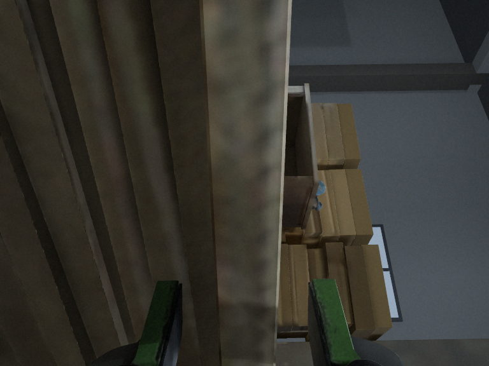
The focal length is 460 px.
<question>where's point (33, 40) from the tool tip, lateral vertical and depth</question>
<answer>7.5 centimetres to the left, 8.3 centimetres up, 4.2 centimetres forward</answer>
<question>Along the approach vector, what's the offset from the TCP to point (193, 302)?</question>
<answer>around 5.1 centimetres</answer>
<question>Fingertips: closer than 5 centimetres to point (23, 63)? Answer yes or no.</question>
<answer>no</answer>
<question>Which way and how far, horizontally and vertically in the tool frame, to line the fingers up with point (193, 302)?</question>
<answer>2.4 centimetres to the left, 3.7 centimetres down</answer>
